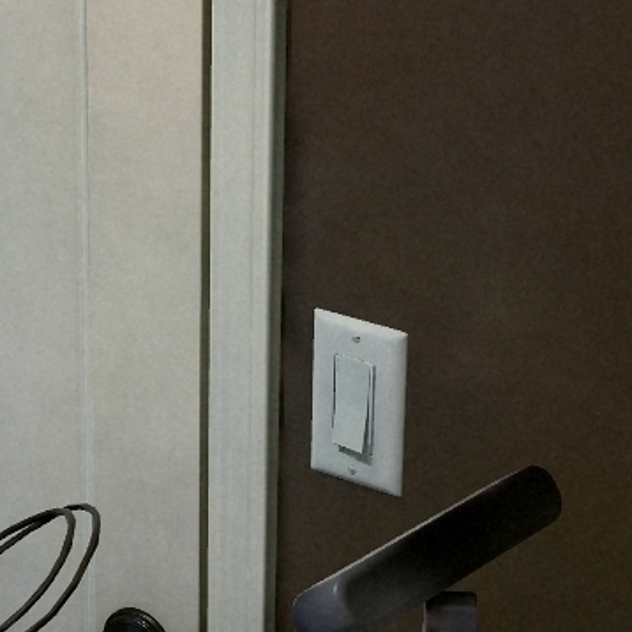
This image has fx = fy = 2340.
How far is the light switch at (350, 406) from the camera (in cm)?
164.1
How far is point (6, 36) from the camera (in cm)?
169.5
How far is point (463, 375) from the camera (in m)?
1.517
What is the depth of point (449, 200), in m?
1.483
